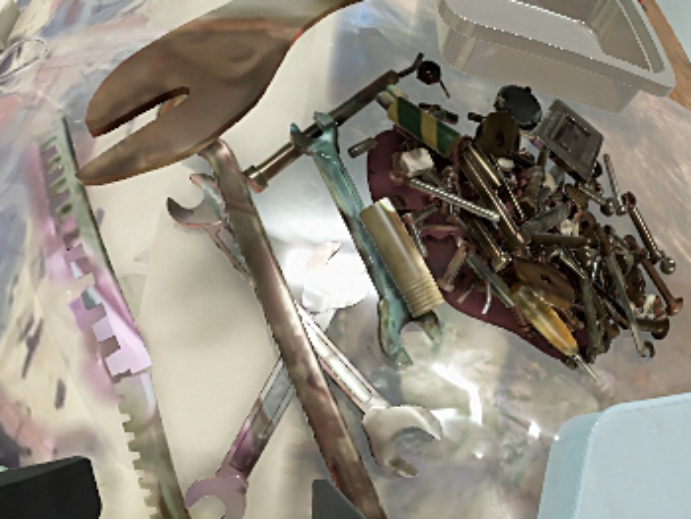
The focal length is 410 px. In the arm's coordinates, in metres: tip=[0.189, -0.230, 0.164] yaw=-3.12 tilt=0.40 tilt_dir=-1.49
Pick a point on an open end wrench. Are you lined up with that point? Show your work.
Open end wrench: pixel (263, 413)
Going straight down, the gripper lands at: (261, 427)
Error right in the picture ≈ 0.001 m
Error up in the picture ≈ 0.007 m
Picture right, in the arm's axes = (cos(yaw), sin(yaw)) = (cos(-3.12), sin(-3.12)) = (-1.000, -0.022)
Picture up, in the arm's axes = (-sin(yaw), cos(yaw)) = (0.022, -1.000)
Move = error right × picture right + error up × picture up = 0.001 × (-1.000, -0.022) + 0.007 × (0.022, -1.000) = (-0.001, -0.007) m
Target = tip + move = (0.189, -0.230) + (-0.001, -0.007) = (0.188, -0.237) m
Distance to move = √((-0.001)² + (-0.007)²) = 0.007 m
Lined up (within 0.02 m)? 0.007 < 0.02, so yes
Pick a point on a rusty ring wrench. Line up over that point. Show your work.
Rusty ring wrench: pixel (273, 283)
Going straight down, the gripper lands at: (261, 427)
Error right in the picture ≈ 0.006 m
Error up in the picture ≈ 0.066 m
Picture right, in the arm's axes = (cos(yaw), sin(yaw)) = (cos(-3.12), sin(-3.12)) = (-1.000, -0.022)
Picture up, in the arm's axes = (-sin(yaw), cos(yaw)) = (0.022, -1.000)
Move = error right × picture right + error up × picture up = 0.006 × (-1.000, -0.022) + 0.066 × (0.022, -1.000) = (-0.005, -0.066) m
Target = tip + move = (0.189, -0.230) + (-0.005, -0.066) = (0.184, -0.296) m
Distance to move = √((-0.005)² + (-0.066)²) = 0.066 m
Already lined up (within 0.02 m)? 0.066 ≥ 0.02, so no
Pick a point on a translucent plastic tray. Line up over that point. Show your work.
Translucent plastic tray: pixel (498, 28)
Going straight down, the gripper lands at: (261, 427)
Error right in the picture ≈ 0.129 m
Error up in the picture ≈ 0.191 m
Picture right, in the arm's axes = (cos(yaw), sin(yaw)) = (cos(-3.12), sin(-3.12)) = (-1.000, -0.022)
Picture up, in the arm's axes = (-sin(yaw), cos(yaw)) = (0.022, -1.000)
Move = error right × picture right + error up × picture up = 0.129 × (-1.000, -0.022) + 0.191 × (0.022, -1.000) = (-0.125, -0.194) m
Target = tip + move = (0.189, -0.230) + (-0.125, -0.194) = (0.064, -0.424) m
Distance to move = √((-0.125)² + (-0.194)²) = 0.231 m
Already lined up (within 0.02 m)? 0.231 ≥ 0.02, so no
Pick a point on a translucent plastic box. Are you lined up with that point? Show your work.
Translucent plastic box: pixel (573, 478)
Going straight down, the gripper lands at: (261, 427)
Error right in the picture ≈ 0.138 m
Error up in the picture ≈ -0.035 m
Picture right, in the arm's axes = (cos(yaw), sin(yaw)) = (cos(-3.12), sin(-3.12)) = (-1.000, -0.022)
Picture up, in the arm's axes = (-sin(yaw), cos(yaw)) = (0.022, -1.000)
Move = error right × picture right + error up × picture up = 0.138 × (-1.000, -0.022) + (-0.035) × (0.022, -1.000) = (-0.139, 0.032) m
Target = tip + move = (0.189, -0.230) + (-0.139, 0.032) = (0.050, -0.198) m
Distance to move = √((-0.139)² + 0.032²) = 0.143 m
Lined up (within 0.02 m)? 0.143 ≥ 0.02, so no
